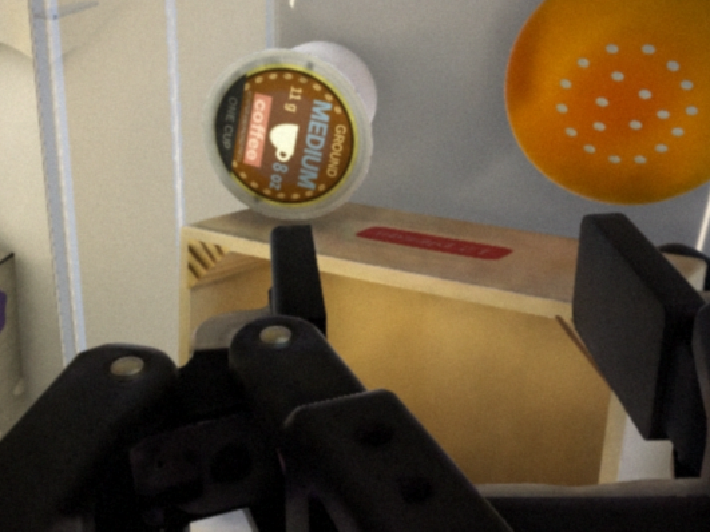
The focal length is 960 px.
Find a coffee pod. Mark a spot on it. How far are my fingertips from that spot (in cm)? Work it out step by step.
Where the fingertips would meet: pixel (441, 260), depth ≈ 16.9 cm
Coffee pod: pixel (301, 108), depth ≈ 27.1 cm
Forward = object depth - fingertip depth = 27.1 - 16.9 = 10.2 cm
Right of the fingertips ≈ -1.9 cm
Down from the fingertips ≈ -4.1 cm
Straight-line distance = √(forward² + right² + down²) = √(10.2² + (-1.9)² + (-4.1)²) = 11.2 cm
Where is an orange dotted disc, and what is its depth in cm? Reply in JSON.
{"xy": [650, 114], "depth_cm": 26.5}
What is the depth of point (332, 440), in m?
0.093
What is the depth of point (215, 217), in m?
0.292
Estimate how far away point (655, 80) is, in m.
0.261
